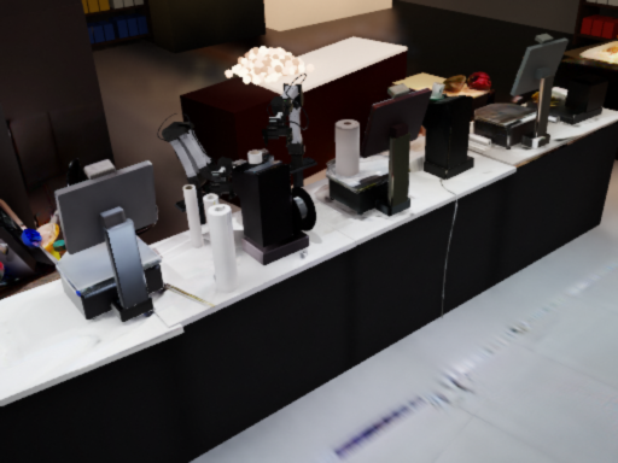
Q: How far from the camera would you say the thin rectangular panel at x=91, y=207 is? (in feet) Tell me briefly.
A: About 7.3 ft from the camera.
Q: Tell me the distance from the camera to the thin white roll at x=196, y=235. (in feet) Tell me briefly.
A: 9.5 ft, roughly.
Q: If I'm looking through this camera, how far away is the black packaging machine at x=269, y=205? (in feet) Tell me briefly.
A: Approximately 8.8 ft.
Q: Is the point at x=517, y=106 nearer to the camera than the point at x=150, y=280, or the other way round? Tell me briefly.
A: Going with the point at x=150, y=280.
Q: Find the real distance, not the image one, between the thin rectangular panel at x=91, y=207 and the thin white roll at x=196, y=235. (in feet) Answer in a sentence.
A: I get 2.3 ft.
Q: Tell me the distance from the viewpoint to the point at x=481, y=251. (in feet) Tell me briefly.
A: Maybe 12.1 ft.
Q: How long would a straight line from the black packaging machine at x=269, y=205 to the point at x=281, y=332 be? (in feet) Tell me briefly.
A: 2.0 ft or so.
